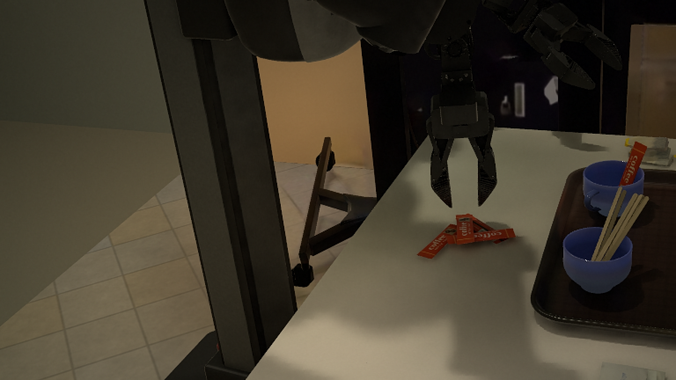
<question>What's the camera's distance to the spot at 378,171? Answer in a sentence.</question>
<answer>I'd say 8.6 ft.</answer>
<question>For this image, determine the depth of the blue cup located at 593,279. Answer in a sentence.</question>
<answer>Its depth is about 3.7 ft.</answer>
<question>At what distance from the camera does the coffee sachet located at 467,234 appear? Tell me briefly.</question>
<answer>4.3 ft from the camera.</answer>
<question>Compute the depth of the stirrer located at 630,206 in camera coordinates. Tell me briefly.</question>
<answer>Approximately 3.8 ft.</answer>
<question>Tell me how far into the scene the spot at 73,320 sits, measured from the camera. Tell me briefly.</question>
<answer>Estimated at 8.4 ft.</answer>
<question>Is it more than 2.7 ft from the camera to the spot at 559,150?</question>
<answer>yes</answer>
<question>Length of the straight line joining the spot at 559,150 and the coffee sachet located at 467,234? Answer in a sentence.</question>
<answer>The distance is about 1.1 ft.</answer>
